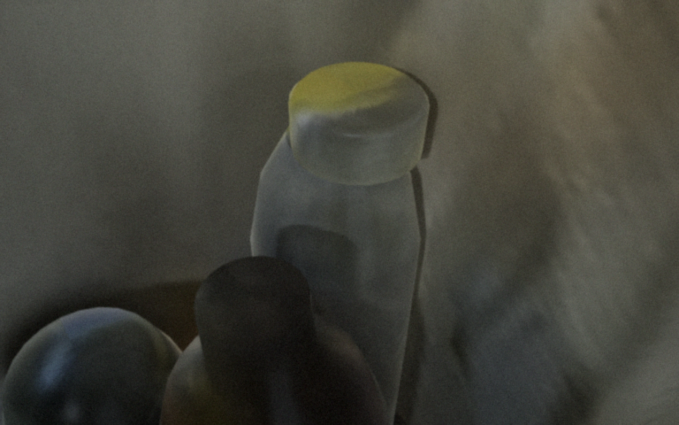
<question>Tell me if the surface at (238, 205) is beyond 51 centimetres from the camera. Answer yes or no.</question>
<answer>no</answer>
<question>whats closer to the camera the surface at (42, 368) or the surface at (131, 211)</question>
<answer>the surface at (42, 368)</answer>
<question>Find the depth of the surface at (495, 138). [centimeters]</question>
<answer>14.5 centimetres</answer>
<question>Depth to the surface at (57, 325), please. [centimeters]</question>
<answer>18.0 centimetres</answer>
